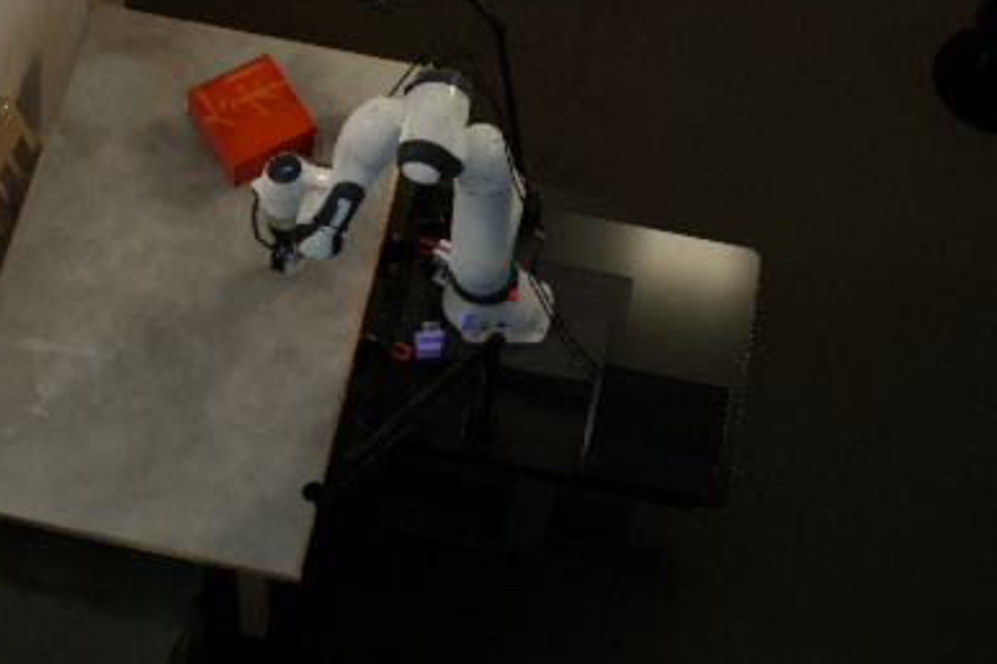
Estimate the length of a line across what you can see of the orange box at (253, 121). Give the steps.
Real span ≈ 21.5 cm
Edge pixels: (207, 143), (298, 100)
Span in pixels = √((298 − 207)² + (143 − 100)²) = 101 px
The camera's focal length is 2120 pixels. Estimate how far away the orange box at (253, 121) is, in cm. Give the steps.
Depth = focal length × real span ÷ span in pixels = 2120 × 21.5 ÷ 101 = 451.3 cm
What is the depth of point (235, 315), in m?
4.366
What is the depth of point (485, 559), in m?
4.901
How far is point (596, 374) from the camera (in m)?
4.265
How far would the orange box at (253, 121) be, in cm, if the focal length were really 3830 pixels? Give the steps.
Depth = focal length × real span ÷ span in pixels = 3830 × 21.5 ÷ 101 = 815.3 cm
